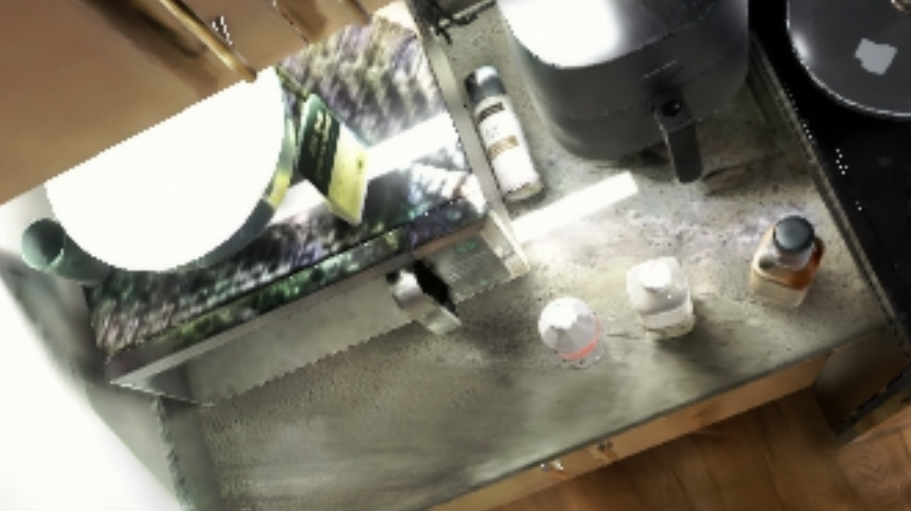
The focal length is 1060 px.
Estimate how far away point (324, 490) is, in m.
1.42
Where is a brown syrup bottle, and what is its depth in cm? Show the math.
Pixel: (782, 280)
Opposite edges: (754, 255), (813, 275)
Size in pixels = sqrt((813 - 754)^2 + (275 - 255)^2) = 62 px
Actual size ≈ 6.5 cm
Distance from the camera = focal length * actual size / size in pixels = 1060 * 6.5 / 62 = 111.1 cm
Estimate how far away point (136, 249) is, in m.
1.18
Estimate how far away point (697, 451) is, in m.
2.12
